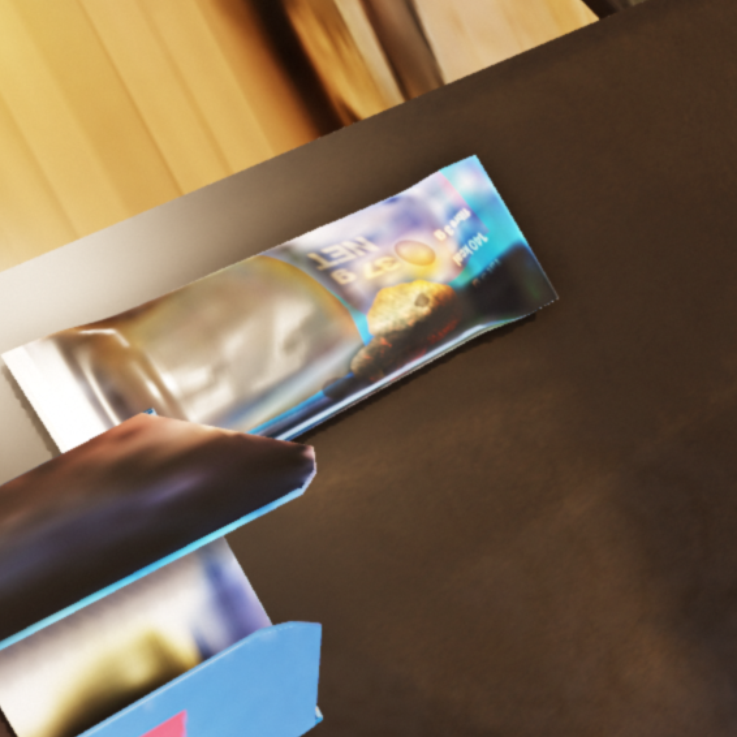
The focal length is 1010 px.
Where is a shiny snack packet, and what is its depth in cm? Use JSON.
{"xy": [274, 353], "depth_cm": 24.0}
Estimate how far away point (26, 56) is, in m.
0.970
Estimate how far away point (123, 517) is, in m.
0.083
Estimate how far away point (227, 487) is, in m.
0.083
